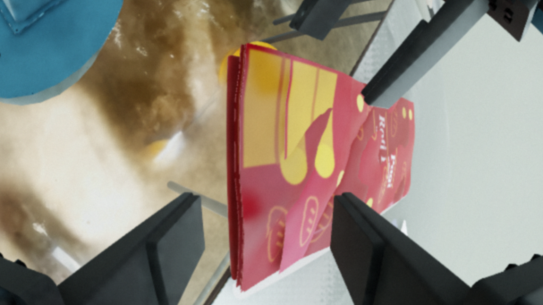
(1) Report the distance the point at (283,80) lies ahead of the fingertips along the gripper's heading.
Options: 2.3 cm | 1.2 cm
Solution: 2.3 cm
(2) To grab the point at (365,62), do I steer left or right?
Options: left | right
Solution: right
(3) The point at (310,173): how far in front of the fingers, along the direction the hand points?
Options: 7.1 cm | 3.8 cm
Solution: 3.8 cm
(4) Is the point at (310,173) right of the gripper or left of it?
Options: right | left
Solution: right
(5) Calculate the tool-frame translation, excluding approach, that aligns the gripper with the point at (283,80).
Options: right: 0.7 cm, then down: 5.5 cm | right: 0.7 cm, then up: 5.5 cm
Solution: right: 0.7 cm, then up: 5.5 cm
